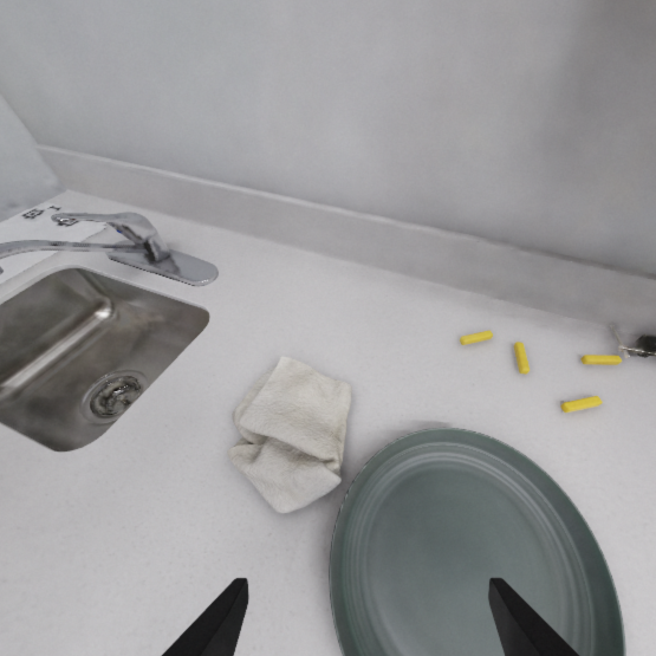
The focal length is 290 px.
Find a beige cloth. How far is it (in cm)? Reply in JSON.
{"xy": [305, 417], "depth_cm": 34.9}
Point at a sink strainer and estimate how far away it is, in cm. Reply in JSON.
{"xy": [121, 393], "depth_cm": 59.8}
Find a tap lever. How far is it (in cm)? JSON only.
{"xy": [135, 233], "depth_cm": 49.3}
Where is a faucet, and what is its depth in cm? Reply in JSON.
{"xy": [195, 273], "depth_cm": 53.8}
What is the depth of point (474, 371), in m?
0.429
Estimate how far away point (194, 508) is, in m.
0.318
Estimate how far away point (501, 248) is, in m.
0.452
